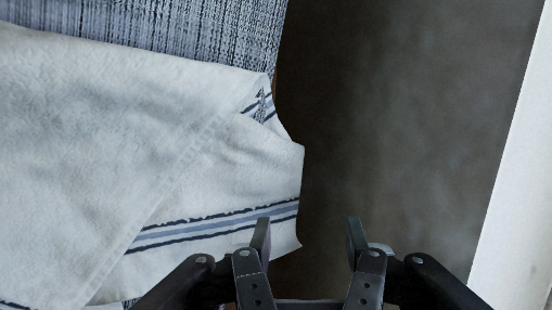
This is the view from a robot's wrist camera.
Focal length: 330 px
distance from camera to the spot at pixel (8, 78) in cm? Reply in plain English.
Answer:
From the lens, the spot at pixel (8, 78) is about 17.7 cm away.
Let me know the depth of the spot at pixel (334, 42). (Unit: cm) Reply in plain English.
Answer:
In camera coordinates, the spot at pixel (334, 42) has a depth of 31.6 cm.
is the spot at pixel (342, 77) behind the spot at pixel (176, 210) depth-wise
Answer:
yes
how far away is the spot at pixel (71, 263) from the camera in this shot
(Unit: cm) Reply in plain English.
Answer:
The spot at pixel (71, 263) is at a depth of 21.0 cm.
What's the distance between the spot at pixel (251, 62) and the spot at pixel (227, 0) in cm? Reply in plain English.
Answer:
The estimated distance from the spot at pixel (227, 0) to the spot at pixel (251, 62) is 3.7 cm.
Give me the depth of the spot at pixel (227, 0). (Unit: cm) Reply in plain English.
Answer:
From the viewpoint of this photo, the spot at pixel (227, 0) is 19.9 cm away.
